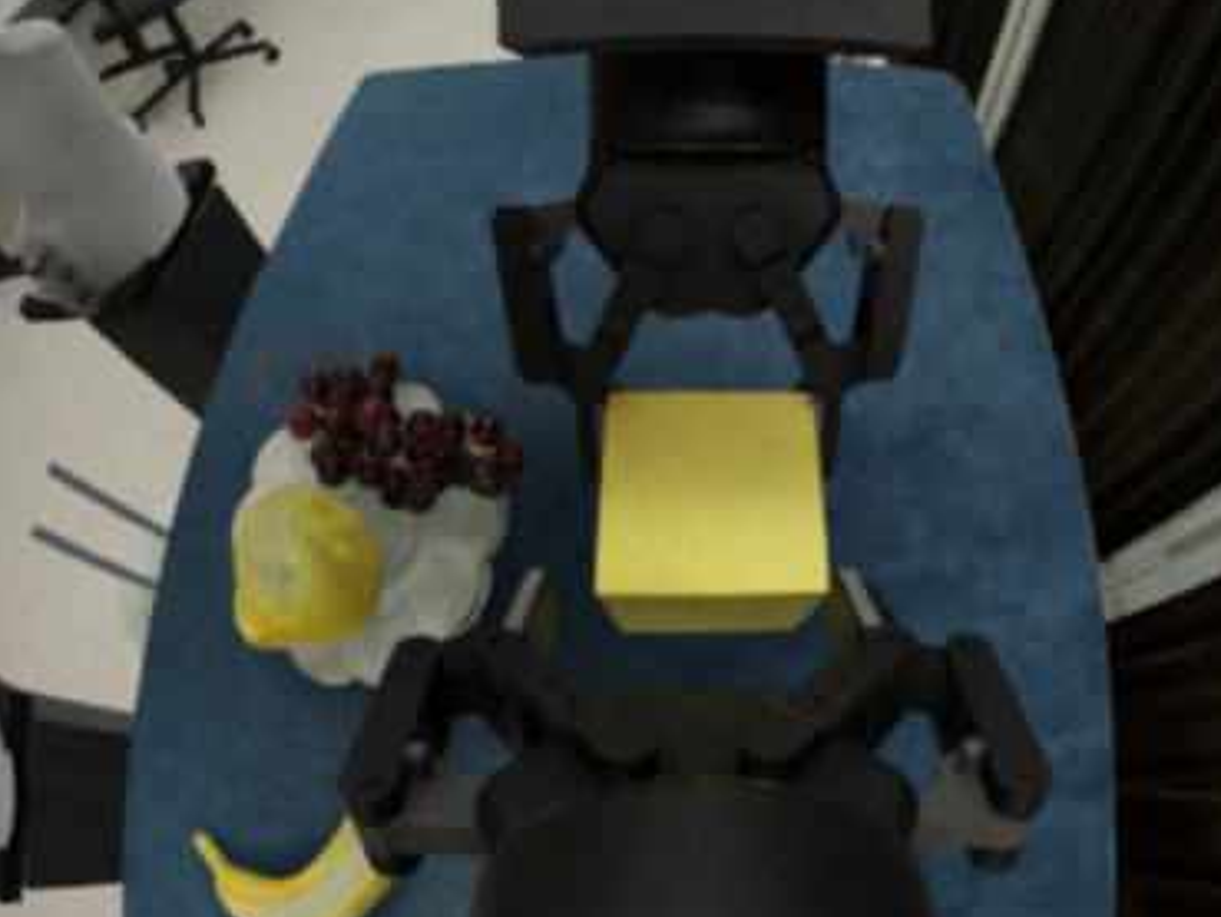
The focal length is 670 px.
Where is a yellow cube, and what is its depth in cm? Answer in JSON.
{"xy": [746, 481], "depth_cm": 21.0}
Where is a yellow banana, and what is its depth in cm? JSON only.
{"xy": [259, 898], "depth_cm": 23.4}
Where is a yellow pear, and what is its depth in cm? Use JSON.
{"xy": [299, 544], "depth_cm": 25.1}
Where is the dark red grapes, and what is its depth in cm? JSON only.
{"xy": [382, 441], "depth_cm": 29.5}
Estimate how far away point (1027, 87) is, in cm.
56.5
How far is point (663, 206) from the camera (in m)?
0.198
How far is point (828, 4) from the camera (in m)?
0.118
